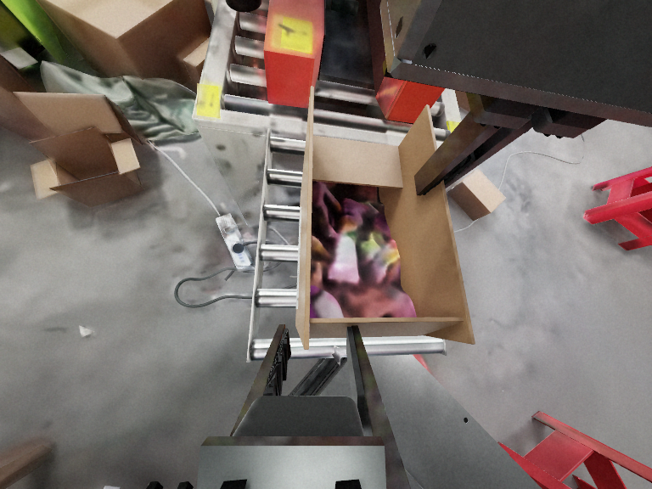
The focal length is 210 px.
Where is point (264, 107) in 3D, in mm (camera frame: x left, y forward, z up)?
(110, 379, 245)

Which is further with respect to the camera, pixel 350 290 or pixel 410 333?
pixel 350 290

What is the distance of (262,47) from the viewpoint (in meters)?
0.420

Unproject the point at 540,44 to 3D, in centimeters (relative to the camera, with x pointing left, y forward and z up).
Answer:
(-7.0, 7.0, 6.6)

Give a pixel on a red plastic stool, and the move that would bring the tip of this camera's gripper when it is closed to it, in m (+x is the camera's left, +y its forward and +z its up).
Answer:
[631, 213], offset (-1.593, 0.967, 0.222)

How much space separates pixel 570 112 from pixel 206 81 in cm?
48.8

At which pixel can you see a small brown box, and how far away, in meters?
(470, 191), 1.018 meters

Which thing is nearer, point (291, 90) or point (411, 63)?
point (411, 63)

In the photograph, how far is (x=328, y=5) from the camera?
497 millimetres

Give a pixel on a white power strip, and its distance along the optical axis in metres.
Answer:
[238,253], 0.820 metres

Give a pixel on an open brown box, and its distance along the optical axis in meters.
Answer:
(87, 154), 0.760 meters

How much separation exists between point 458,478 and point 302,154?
2.238ft

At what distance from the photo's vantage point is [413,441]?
1.354ft

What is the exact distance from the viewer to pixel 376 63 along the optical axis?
421 millimetres

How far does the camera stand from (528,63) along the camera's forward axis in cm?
7.5

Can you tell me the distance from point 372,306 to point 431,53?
0.169m

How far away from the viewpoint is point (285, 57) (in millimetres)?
306

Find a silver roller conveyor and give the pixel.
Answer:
(296, 146)

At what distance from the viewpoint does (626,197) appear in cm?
112.4

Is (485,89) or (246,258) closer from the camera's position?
(485,89)

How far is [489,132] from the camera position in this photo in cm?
11.9

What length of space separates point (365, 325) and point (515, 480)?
0.621m
